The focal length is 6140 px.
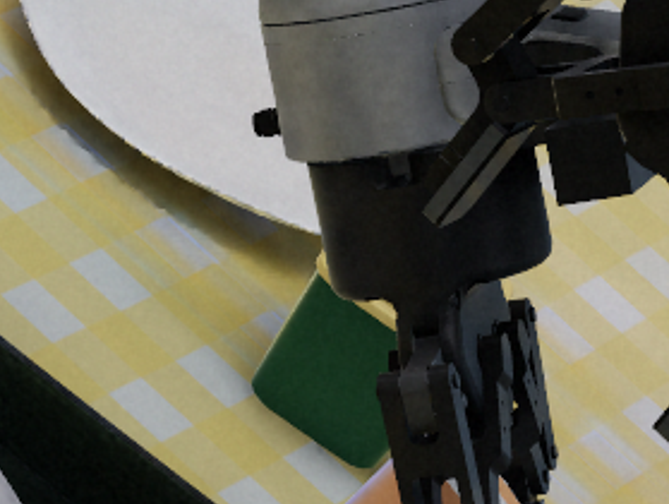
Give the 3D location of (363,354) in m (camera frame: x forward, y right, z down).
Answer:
(2.290, 0.011, 0.038)

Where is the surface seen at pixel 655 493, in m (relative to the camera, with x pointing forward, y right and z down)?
(2.434, 0.128, 0.096)

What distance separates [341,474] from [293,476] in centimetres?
2.8

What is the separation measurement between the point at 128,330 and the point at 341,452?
0.306 feet

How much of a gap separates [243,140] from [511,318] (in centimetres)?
39.0

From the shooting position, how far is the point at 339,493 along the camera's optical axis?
2295 mm

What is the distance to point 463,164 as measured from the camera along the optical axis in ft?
5.817

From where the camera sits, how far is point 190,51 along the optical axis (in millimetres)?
2493

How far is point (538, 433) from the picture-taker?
2.059 metres

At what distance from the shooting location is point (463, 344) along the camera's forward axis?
78.74 inches

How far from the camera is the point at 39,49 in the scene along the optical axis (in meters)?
2.428

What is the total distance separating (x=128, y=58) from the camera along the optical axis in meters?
2.458

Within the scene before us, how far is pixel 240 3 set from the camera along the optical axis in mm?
2534

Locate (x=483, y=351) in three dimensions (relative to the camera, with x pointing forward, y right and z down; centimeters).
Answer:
(201.5, 4.9, 3.3)

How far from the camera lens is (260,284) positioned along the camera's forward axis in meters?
2.384
